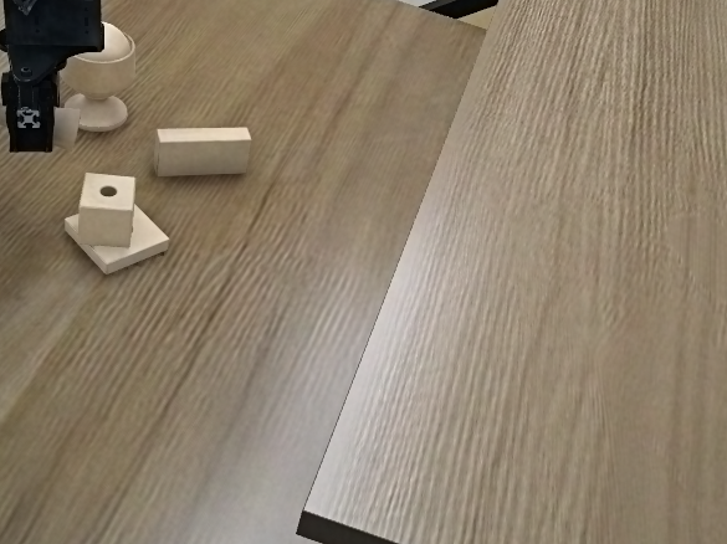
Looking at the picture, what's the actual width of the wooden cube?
3.0 centimeters.

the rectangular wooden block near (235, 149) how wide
3.2 centimeters.

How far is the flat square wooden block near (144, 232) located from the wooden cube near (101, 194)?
3.9 centimeters.

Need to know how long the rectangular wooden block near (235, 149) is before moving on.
6.2 centimeters.

